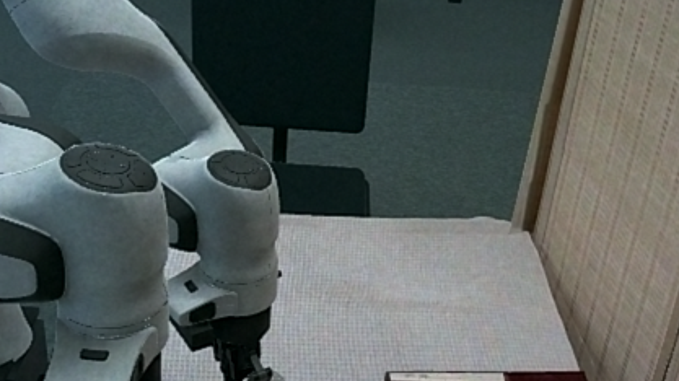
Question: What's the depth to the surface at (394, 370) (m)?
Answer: 1.54

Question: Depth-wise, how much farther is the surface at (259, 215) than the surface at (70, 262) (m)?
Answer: 0.29

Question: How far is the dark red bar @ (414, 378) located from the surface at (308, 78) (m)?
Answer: 1.20

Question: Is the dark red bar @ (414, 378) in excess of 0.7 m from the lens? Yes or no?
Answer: yes

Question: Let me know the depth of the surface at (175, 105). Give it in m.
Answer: 1.22

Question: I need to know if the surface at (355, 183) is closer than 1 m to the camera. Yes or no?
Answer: no

